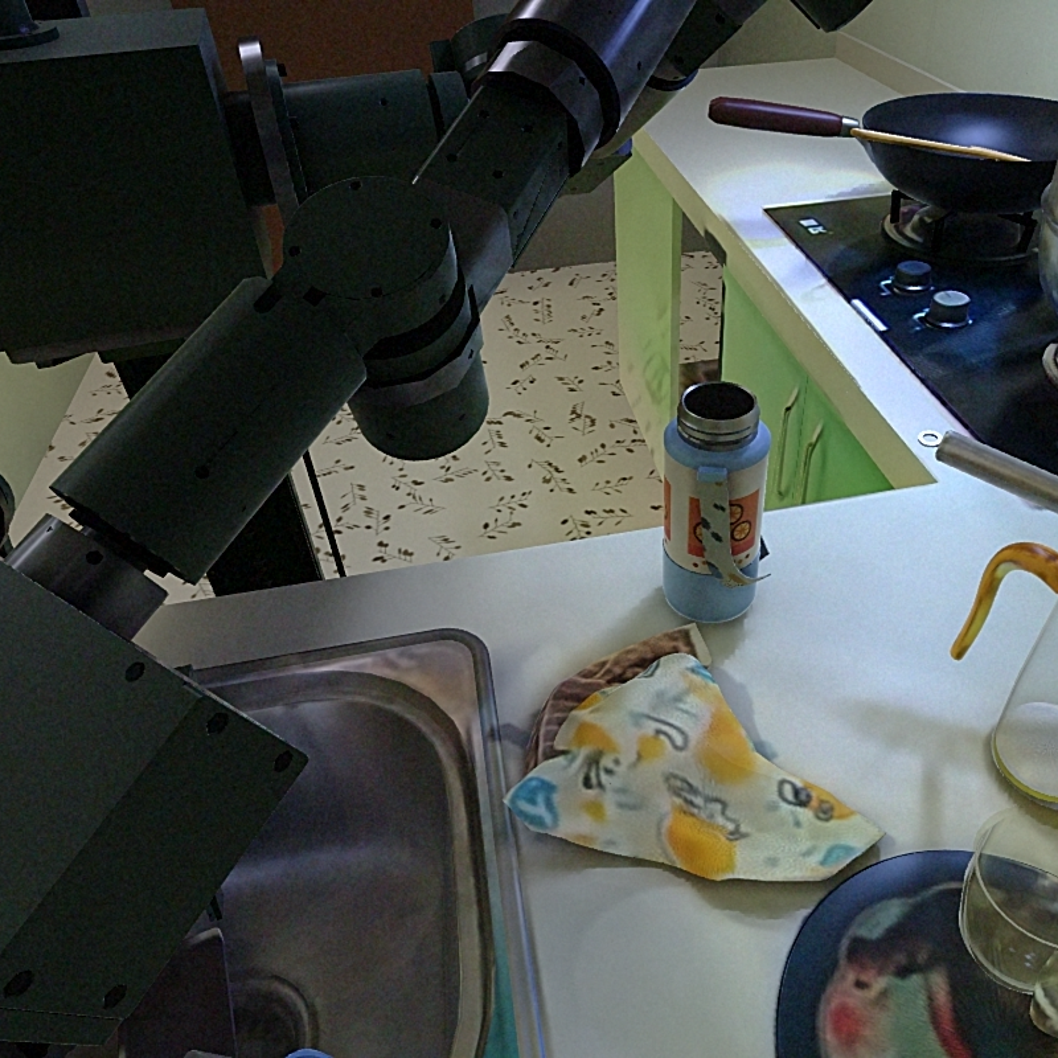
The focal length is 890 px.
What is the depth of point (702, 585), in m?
0.619
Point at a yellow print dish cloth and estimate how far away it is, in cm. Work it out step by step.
Position in the image: (655, 755)
Edge pixels: (574, 709), (762, 880)
Apparent span = sqrt((762 - 574)**2 + (880 - 709)**2) = 254 px
Real span ~ 14.8 cm
Distance = focal length * real span / apparent span = 890 * 14.8 / 254 = 51.9 cm
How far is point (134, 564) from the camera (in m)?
0.232
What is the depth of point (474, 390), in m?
0.329
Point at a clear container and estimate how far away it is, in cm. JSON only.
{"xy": [1026, 858], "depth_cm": 45.7}
